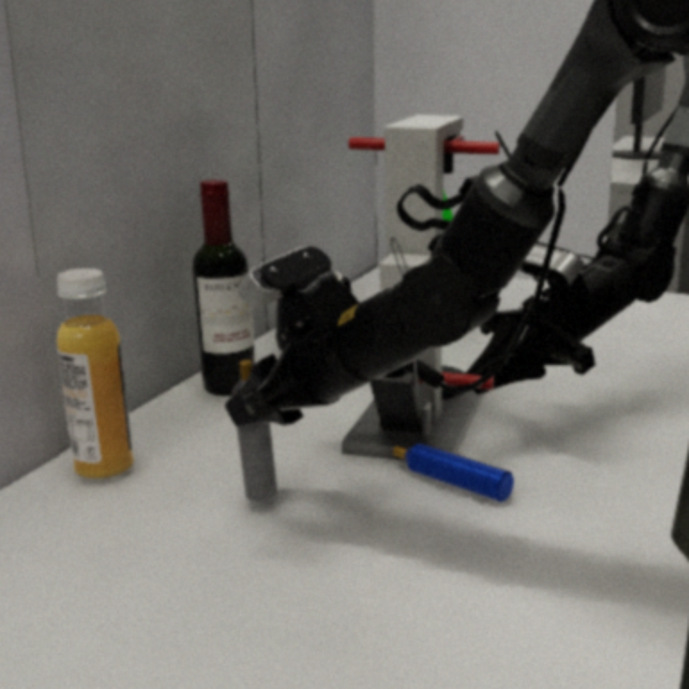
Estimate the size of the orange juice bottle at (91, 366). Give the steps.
Real span ≈ 17.0 cm
Edge pixels: (82, 295), (105, 477)
Span in pixels = √((105 - 82)² + (477 - 295)²) = 183 px
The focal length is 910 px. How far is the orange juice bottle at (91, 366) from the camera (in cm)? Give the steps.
Depth = focal length · real span / span in pixels = 910 · 17.0 / 183 = 84.5 cm
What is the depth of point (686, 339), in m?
1.24
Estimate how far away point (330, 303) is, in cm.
68.9
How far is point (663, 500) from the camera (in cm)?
81.0
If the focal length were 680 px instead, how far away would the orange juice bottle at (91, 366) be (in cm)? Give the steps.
Depth = focal length · real span / span in pixels = 680 · 17.0 / 183 = 63.2 cm
